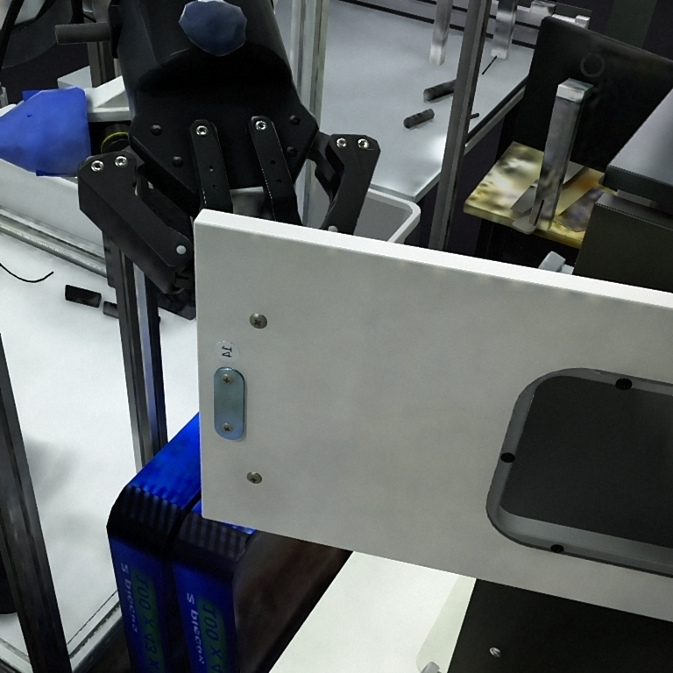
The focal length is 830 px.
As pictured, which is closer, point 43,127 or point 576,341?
point 576,341

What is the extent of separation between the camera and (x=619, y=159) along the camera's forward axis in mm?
296

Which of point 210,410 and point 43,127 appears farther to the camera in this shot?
point 43,127

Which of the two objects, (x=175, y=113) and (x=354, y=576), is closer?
(x=175, y=113)

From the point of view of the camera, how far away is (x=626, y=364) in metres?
0.26

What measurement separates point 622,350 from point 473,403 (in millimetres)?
54

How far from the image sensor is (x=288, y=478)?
0.33 m

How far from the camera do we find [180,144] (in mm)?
344

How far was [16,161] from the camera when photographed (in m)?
0.43

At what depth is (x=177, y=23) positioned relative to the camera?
33.9 cm

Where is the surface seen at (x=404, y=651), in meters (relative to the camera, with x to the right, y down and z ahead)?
(0.092, 0.427, 1.119)

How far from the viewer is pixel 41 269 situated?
1966 millimetres

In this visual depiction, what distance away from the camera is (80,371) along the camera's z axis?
1.70 metres

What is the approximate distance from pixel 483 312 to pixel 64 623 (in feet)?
3.88

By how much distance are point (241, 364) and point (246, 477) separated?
0.06 meters

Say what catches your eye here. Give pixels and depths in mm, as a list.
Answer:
- small black block [71,295]: 1866 mm

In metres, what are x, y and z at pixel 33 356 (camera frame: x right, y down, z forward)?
(-0.632, 0.041, 1.723)

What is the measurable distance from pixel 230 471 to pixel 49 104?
0.21 meters
